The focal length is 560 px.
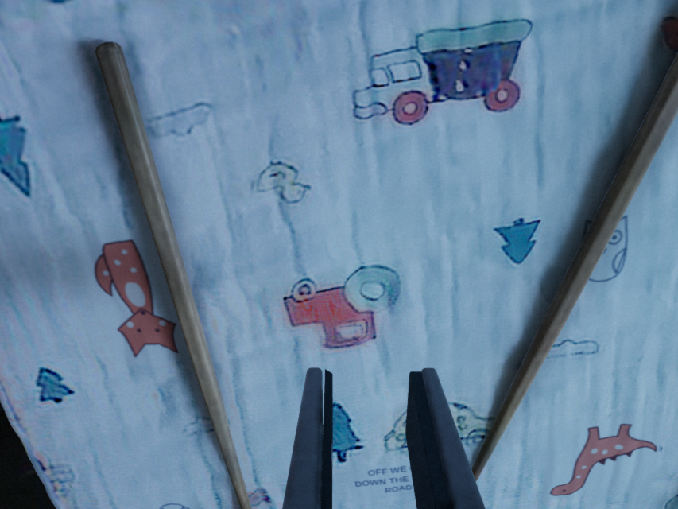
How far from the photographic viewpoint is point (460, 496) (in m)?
0.109

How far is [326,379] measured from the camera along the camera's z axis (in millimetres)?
144

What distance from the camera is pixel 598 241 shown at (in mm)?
198

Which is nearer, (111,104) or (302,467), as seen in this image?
(302,467)

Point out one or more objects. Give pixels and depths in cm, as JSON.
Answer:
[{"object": "wooden chopstick", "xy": [594, 241], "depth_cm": 19.8}]

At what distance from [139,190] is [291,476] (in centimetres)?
11.6

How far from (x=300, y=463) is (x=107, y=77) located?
129 millimetres

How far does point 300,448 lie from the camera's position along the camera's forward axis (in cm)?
12.1

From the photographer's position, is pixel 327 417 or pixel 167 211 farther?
pixel 167 211

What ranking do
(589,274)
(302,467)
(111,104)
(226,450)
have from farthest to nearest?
1. (226,450)
2. (589,274)
3. (111,104)
4. (302,467)

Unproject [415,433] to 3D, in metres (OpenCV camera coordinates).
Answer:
(0.018, 0.043, 0.136)

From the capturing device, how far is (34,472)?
0.867m

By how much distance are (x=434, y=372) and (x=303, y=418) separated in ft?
0.121

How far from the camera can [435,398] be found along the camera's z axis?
0.135m

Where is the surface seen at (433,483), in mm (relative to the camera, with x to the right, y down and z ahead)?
(19, 46, 113)

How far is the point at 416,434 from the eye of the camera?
0.133m

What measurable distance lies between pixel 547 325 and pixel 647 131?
0.077 m

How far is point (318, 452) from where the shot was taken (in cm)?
12.1
